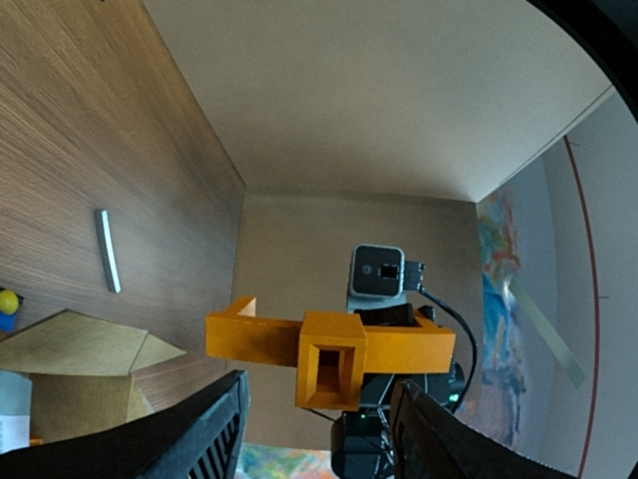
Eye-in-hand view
Judge whether the orange bracket at [336, 364] lies more than 8 centimeters away from the camera.
Options: No | Yes
-> Yes
How much distance separates the camera from pixel [268, 354]?
Options: 18 centimeters | 8 centimeters | 12 centimeters
-> 12 centimeters
Pixel [229, 448] is how far from the orange bracket at [336, 364]?
Options: 9 centimeters | 14 centimeters | 6 centimeters
-> 6 centimeters
For this image, determine the depth of pixel [229, 448].
Options: 7 centimeters | 4 centimeters
-> 7 centimeters
Which has the lower depth value, pixel [418, 88] or pixel [95, 218]?
Options: pixel [95, 218] | pixel [418, 88]
-> pixel [95, 218]
Could you figure out which of pixel [350, 466] and pixel [252, 91] is farther away?
Options: pixel [350, 466] | pixel [252, 91]
-> pixel [252, 91]
Pixel [350, 466] is how far from pixel [95, 218]?
Options: 14 centimeters | 39 centimeters | 23 centimeters
-> 39 centimeters
What's the z-distance of pixel [240, 328] from the camera?
Options: 60 centimeters | 20 centimeters | 12 centimeters | 35 centimeters
-> 12 centimeters
